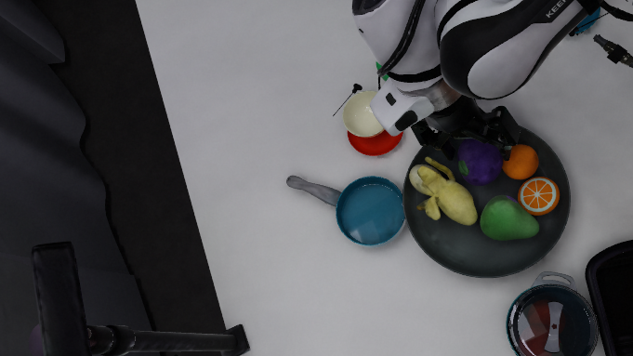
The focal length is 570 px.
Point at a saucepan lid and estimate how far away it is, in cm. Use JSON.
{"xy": [547, 324], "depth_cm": 75.0}
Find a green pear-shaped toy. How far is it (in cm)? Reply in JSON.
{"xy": [498, 220], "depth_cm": 82.4}
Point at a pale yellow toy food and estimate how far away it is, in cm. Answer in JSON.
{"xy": [436, 187], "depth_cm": 85.8}
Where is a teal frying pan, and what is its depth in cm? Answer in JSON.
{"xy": [368, 205], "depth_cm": 93.0}
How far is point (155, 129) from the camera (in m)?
1.942
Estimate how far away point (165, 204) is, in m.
1.857
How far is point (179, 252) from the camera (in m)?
1.801
